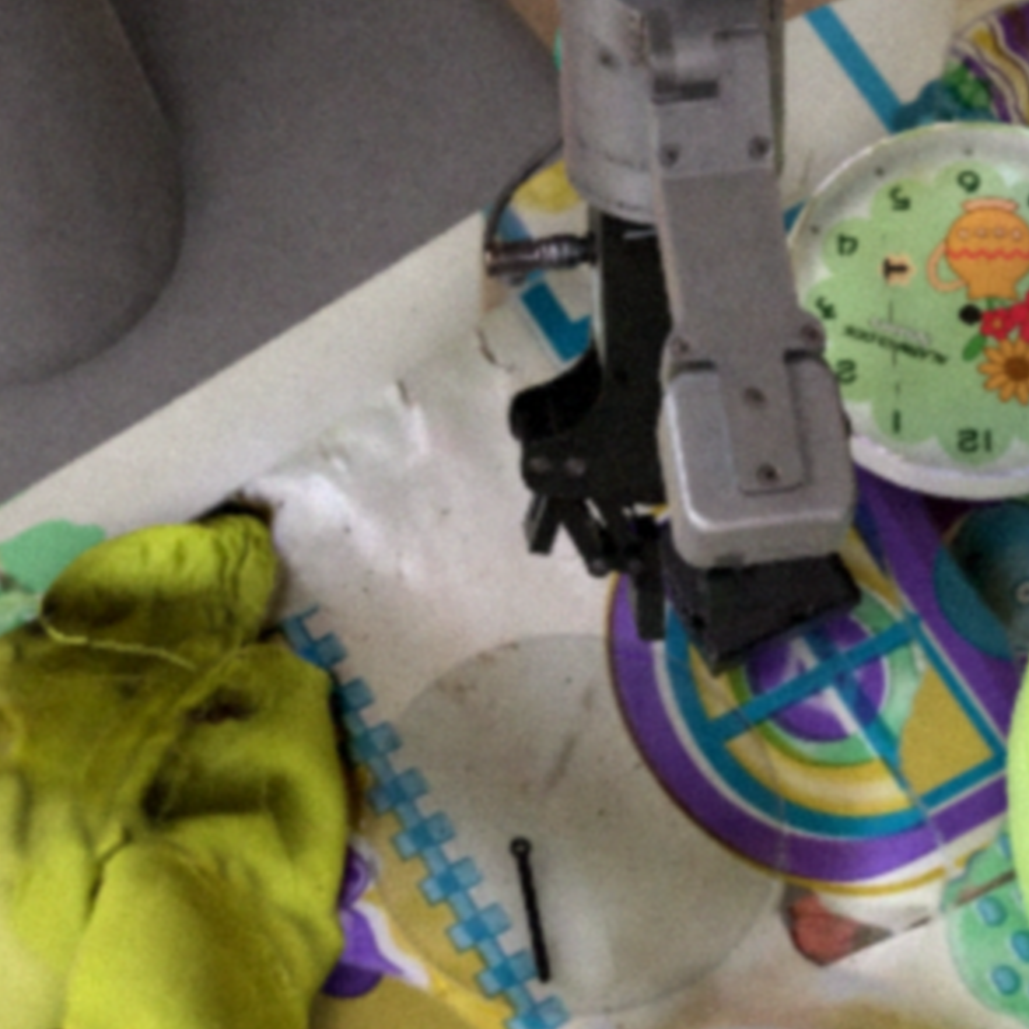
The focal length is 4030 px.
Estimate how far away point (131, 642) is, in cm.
117.3
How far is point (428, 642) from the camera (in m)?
1.195
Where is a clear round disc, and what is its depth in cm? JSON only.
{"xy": [586, 785], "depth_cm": 117.3}
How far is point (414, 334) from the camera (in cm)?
123.4
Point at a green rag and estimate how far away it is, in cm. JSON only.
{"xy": [162, 820], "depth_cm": 114.6}
